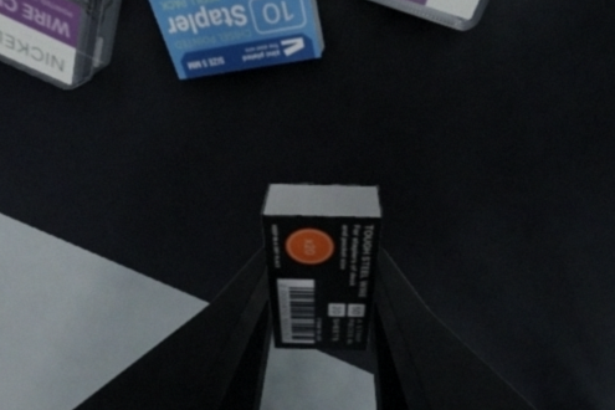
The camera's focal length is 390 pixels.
The fingertips would draw even with the blue staple box at pixel <276, 26> after a forward move of 5 centimetres.
In this image, the blue staple box at pixel <276, 26> sits on the gripper's left.
